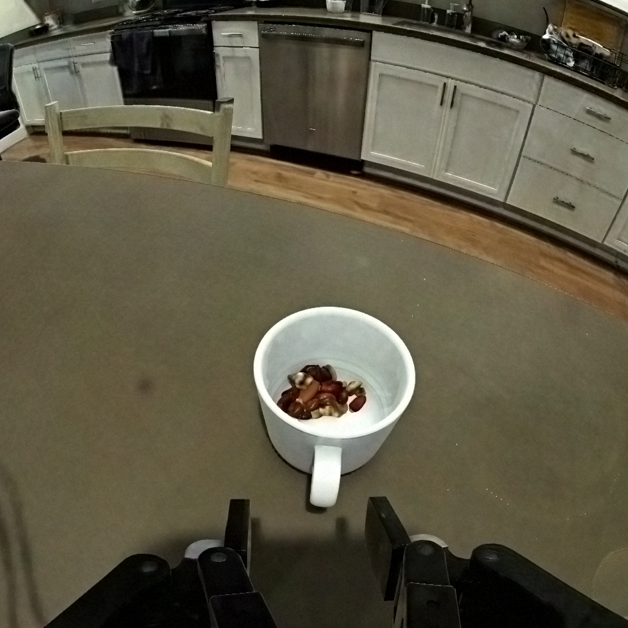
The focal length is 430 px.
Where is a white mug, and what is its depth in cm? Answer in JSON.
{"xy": [342, 338], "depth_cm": 27.6}
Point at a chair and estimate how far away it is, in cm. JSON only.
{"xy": [221, 145], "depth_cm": 62.3}
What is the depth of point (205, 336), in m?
0.348
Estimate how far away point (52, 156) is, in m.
0.761
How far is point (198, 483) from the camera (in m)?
0.273
